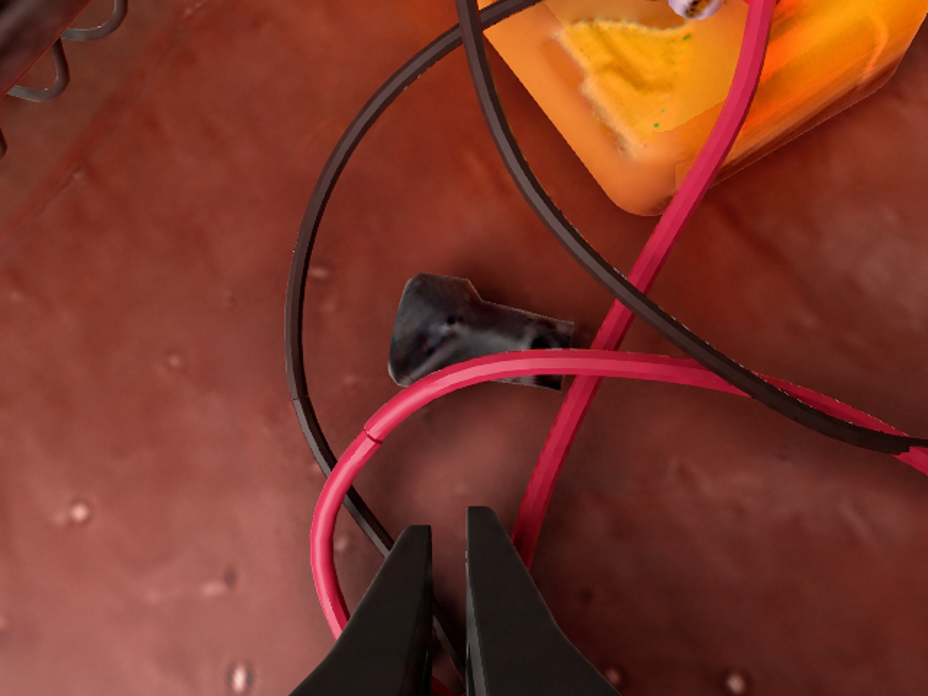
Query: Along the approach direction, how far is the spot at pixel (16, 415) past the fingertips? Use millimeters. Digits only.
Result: 33
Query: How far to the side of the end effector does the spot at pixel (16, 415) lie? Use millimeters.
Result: left 67
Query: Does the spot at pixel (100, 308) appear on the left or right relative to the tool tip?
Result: left
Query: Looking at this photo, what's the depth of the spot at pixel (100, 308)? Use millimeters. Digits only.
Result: 164
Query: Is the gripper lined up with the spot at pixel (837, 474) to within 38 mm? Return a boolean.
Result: false
